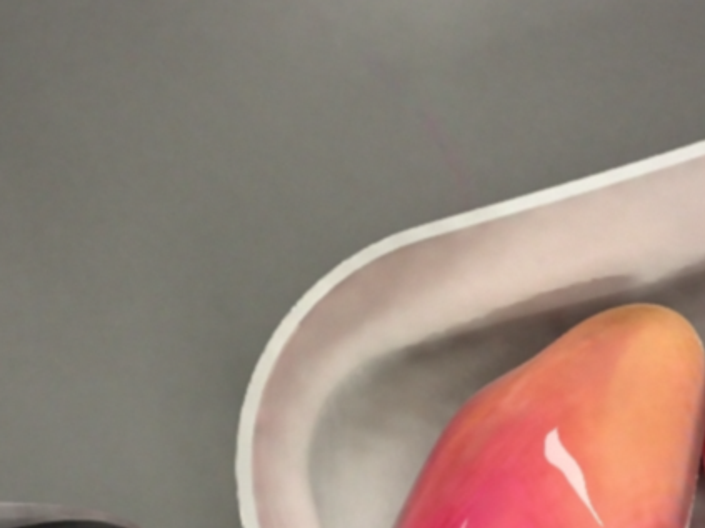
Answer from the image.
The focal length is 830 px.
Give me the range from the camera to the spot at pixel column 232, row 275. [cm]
25.5
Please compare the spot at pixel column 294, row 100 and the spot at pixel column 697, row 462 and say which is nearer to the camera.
spot at pixel column 697, row 462
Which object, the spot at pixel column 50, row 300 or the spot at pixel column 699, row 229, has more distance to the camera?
spot at pixel column 50, row 300
